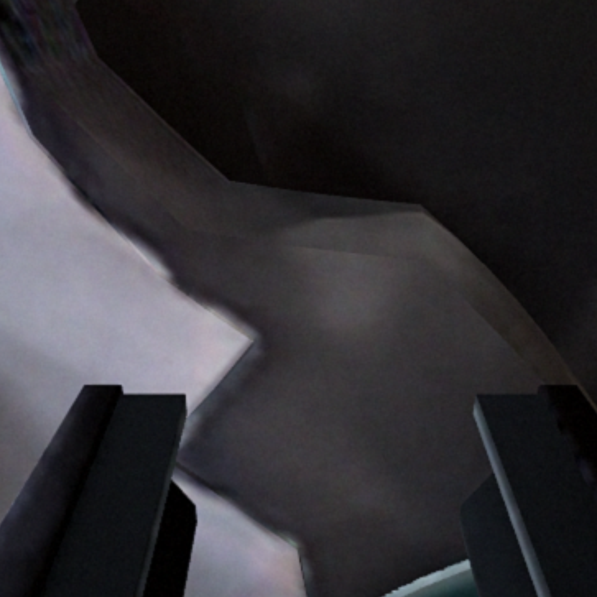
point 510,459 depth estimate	0.07 metres
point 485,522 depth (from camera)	0.08 metres
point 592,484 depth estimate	0.07 metres
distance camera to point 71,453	0.07 metres
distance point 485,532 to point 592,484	0.02 metres
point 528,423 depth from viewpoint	0.08 metres
